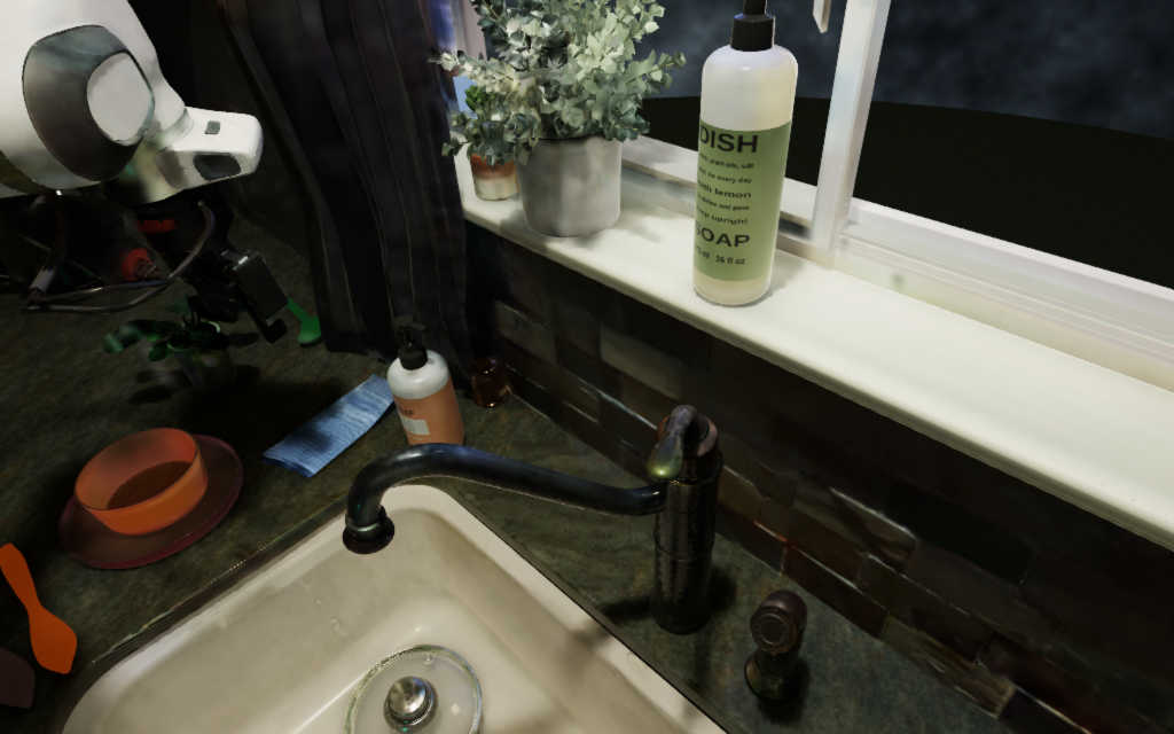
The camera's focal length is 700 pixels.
Query: Figure out the length of the dish soap bottle at <733, 98>.
Result: approximately 0.176 m
Query: How broad is the dark faucet at <675, 454>?
Result: approximately 0.048 m
Query: Width across the dish soap bottle at <733, 98>, please.
Result: approximately 0.060 m
Query: Which is nearer in depth, the dish soap bottle at <733, 98> or the blue cloth?
Result: the dish soap bottle
